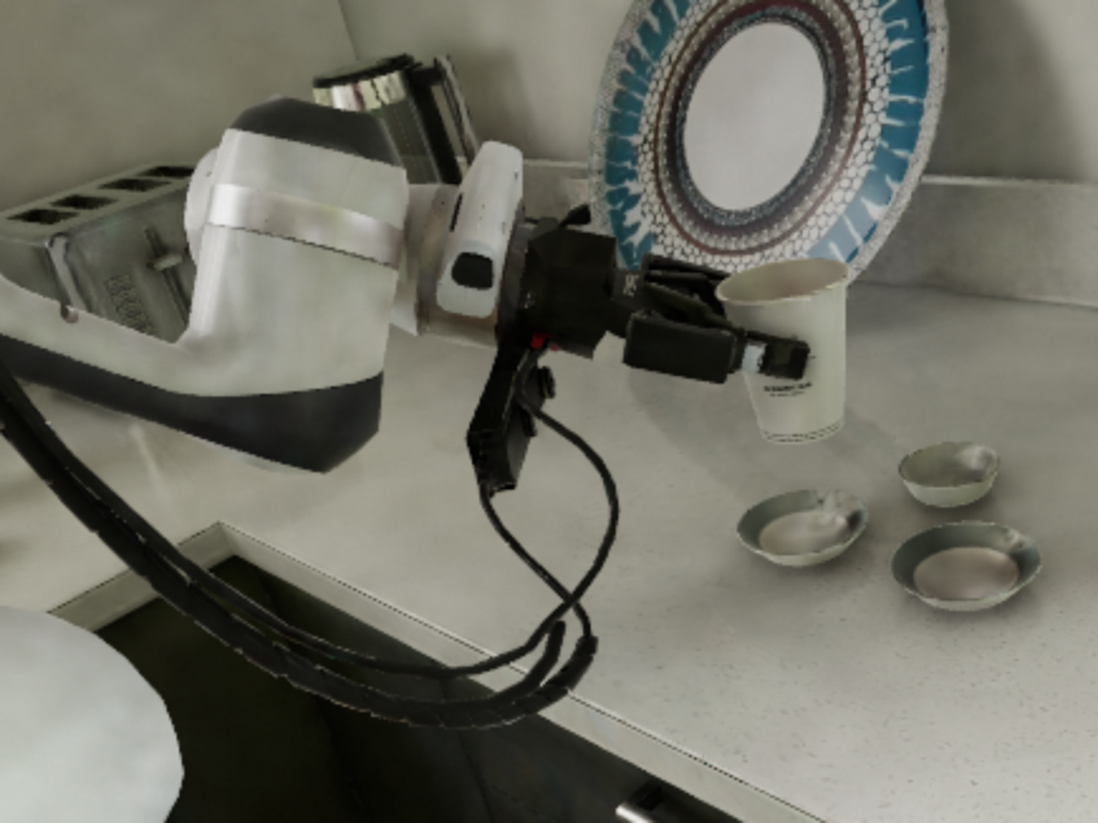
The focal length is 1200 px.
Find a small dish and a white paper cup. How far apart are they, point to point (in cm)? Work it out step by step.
Small dish: at (965, 569), depth ≈ 75.8 cm
White paper cup: at (750, 296), depth ≈ 73.9 cm
Offset in the image plane ≈ 21.6 cm
Depth offset = 75.8 - 73.9 = 1.9 cm
Total distance = √(offset in the image plane² + depth offset²) = √(21.6² + 1.9²) = 21.7 cm
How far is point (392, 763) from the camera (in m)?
1.121
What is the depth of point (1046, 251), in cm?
107.8
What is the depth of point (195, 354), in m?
0.572
